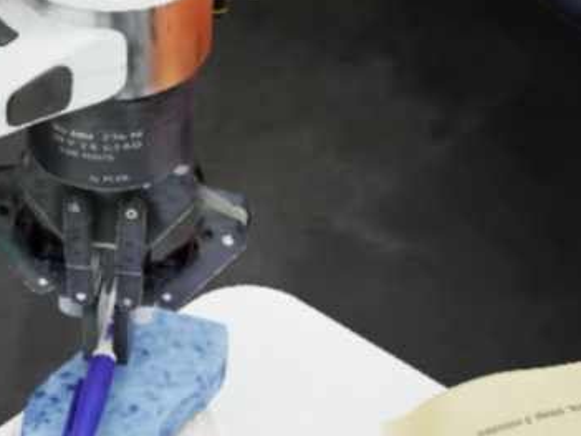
point column 513, row 368 further from lens than point column 168, row 179 Yep.
How far from the camera would you say point column 515, row 295 is? The distance between the lens and point column 515, row 295 is 2.41 m.
For this image, determine the depth of point column 290, row 398. The photo places point column 290, row 398 at a depth of 1.36 m.
Could you check if point column 148, row 372 is closer to the camera than 0.5 m? Nope.
What distance separates point column 535, row 279 from the camera? The camera sees point column 535, row 279 at a depth of 2.43 m.
How far into the scene is point column 480, row 400, counting from the camera? The distance from the camera to point column 480, row 400 comes out to 1.29 m.
Distance from point column 535, row 279 to point column 290, row 398? Point column 290, row 398 and point column 535, row 279 are 1.09 m apart.
